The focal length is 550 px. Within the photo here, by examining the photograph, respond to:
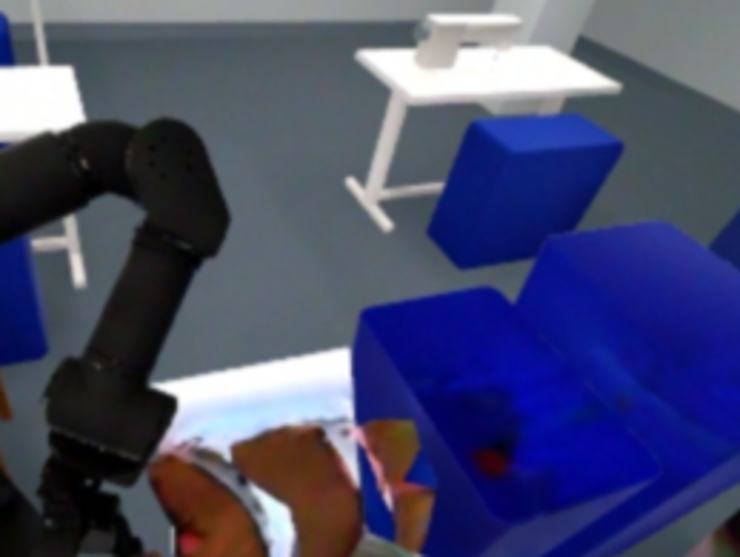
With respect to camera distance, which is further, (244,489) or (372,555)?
(244,489)

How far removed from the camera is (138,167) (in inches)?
19.02

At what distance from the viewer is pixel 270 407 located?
39.29 inches

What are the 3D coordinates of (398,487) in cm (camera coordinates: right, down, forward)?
(3.8, 34.8, 93.3)

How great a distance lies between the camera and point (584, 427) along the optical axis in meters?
1.26

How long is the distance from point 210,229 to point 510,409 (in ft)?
2.99

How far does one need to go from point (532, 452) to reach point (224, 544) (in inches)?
25.87

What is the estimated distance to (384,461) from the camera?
3.168ft

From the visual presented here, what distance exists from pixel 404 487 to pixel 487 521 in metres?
0.21

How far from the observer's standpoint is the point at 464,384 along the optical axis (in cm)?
126.5

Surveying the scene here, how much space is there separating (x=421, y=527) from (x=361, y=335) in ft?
1.79

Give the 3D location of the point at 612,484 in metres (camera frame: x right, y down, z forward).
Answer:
(0.444, 0.396, 1.166)

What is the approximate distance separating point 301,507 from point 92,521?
36.5 centimetres

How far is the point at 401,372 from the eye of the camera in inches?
48.95

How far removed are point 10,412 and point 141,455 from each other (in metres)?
1.46

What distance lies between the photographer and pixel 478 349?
1.36 meters

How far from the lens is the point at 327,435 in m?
0.96

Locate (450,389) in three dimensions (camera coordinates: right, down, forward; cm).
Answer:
(15.7, 24.2, 124.2)

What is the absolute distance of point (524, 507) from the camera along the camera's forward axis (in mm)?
1072
